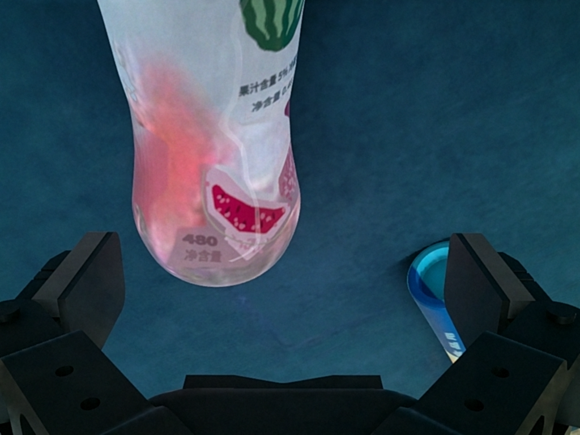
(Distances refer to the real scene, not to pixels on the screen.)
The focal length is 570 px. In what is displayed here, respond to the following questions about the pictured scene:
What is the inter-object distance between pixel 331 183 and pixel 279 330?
0.407 feet

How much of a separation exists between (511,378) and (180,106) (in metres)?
0.129

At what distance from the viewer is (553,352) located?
0.308ft

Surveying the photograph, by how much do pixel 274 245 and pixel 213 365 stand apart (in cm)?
18.7

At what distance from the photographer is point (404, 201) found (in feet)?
1.005

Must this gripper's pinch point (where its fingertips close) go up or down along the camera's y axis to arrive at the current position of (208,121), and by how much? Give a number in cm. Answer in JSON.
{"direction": "up", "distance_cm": 4.1}

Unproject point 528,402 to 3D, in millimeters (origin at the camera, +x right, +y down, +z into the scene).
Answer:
(31, 24, 75)

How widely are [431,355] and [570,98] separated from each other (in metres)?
0.219

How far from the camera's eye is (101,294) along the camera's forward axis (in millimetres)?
132

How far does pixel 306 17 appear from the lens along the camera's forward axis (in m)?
0.226

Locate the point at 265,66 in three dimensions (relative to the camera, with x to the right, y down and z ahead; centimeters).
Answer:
(-0.7, -4.6, 17.3)

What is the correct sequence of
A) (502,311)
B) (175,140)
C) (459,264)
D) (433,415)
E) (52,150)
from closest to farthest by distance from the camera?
1. (433,415)
2. (502,311)
3. (459,264)
4. (175,140)
5. (52,150)

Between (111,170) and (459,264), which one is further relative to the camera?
(111,170)

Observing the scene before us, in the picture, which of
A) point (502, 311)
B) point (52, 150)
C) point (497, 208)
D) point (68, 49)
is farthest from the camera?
point (497, 208)

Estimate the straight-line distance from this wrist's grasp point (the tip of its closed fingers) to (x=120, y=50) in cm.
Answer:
8.1

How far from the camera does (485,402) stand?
7.5 cm

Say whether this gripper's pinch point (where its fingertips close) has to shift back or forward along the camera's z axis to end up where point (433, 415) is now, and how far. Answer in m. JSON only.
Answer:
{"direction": "back", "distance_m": 0.083}

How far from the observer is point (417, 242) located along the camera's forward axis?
1.087 ft

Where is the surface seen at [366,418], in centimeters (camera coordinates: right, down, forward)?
(1.1, 2.8, 8.0)

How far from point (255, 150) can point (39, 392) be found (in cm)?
13.0

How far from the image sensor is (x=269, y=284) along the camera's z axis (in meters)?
0.335

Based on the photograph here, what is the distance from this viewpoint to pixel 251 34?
16.2 centimetres

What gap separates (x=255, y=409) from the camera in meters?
0.082

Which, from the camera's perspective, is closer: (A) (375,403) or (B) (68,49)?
(A) (375,403)

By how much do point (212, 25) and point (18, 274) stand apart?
0.202 metres

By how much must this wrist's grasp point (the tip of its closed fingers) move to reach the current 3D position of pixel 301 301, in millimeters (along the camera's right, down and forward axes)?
(8, 42, 196)

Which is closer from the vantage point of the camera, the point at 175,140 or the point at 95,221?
the point at 175,140
